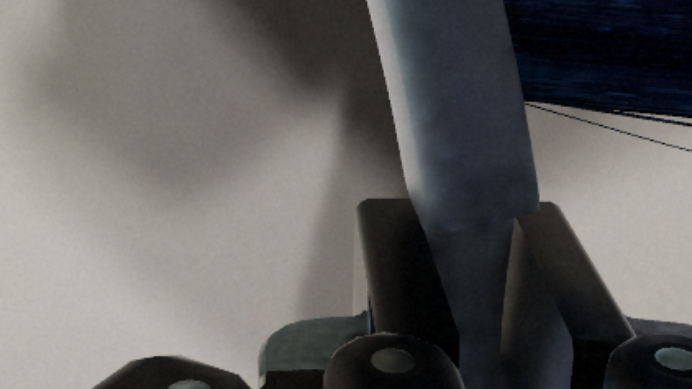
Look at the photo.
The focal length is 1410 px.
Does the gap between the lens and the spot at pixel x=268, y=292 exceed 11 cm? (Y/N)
Y.
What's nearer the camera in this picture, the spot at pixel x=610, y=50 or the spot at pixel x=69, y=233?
spot at pixel x=610, y=50
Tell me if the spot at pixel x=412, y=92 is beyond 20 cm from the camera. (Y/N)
N.
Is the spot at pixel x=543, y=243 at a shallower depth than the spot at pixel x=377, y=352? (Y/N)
N.
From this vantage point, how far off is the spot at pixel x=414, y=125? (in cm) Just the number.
14.3
